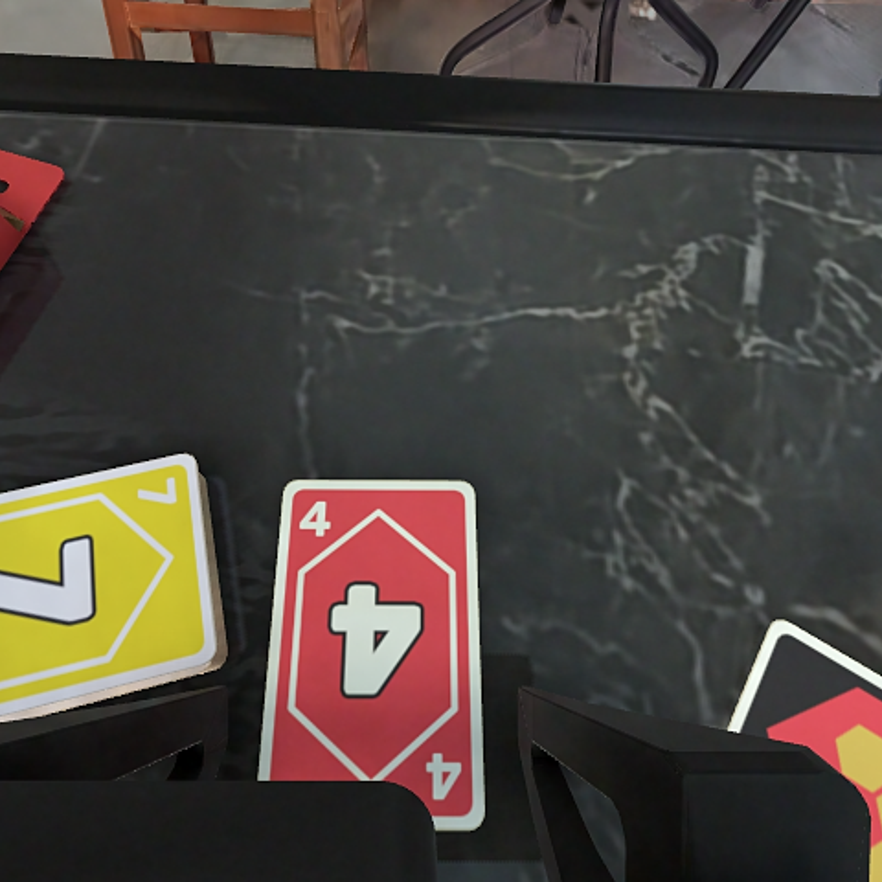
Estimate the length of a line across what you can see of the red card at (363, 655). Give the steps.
True size ≈ 5.6 cm
Edge pixels: (268, 655), (479, 655)
Size in pixels = 479 - 268 = 211 px
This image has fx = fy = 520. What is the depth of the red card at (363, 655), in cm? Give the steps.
Depth = focal length · true size / size in pixels = 520 · 5.6 / 211 = 13.8 cm
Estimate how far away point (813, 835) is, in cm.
5.6
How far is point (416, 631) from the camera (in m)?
0.141
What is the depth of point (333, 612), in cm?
14.2
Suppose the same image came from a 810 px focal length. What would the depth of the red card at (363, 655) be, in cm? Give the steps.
Depth = focal length · true size / size in pixels = 810 · 5.6 / 211 = 21.5 cm
